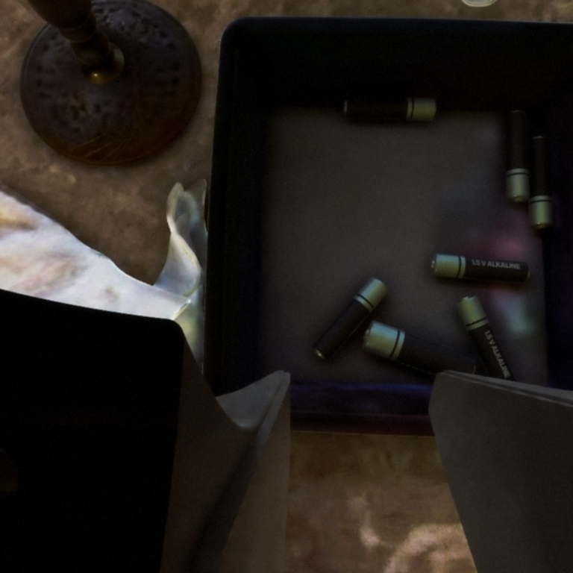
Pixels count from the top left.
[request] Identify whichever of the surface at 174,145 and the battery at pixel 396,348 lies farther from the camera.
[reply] surface at 174,145
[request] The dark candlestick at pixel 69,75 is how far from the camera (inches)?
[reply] 10.5
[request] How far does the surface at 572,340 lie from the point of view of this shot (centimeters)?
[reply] 23.9
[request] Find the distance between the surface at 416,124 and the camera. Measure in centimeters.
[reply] 27.2
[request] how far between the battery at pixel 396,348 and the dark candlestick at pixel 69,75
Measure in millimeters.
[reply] 205
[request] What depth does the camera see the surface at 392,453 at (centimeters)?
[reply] 25.4
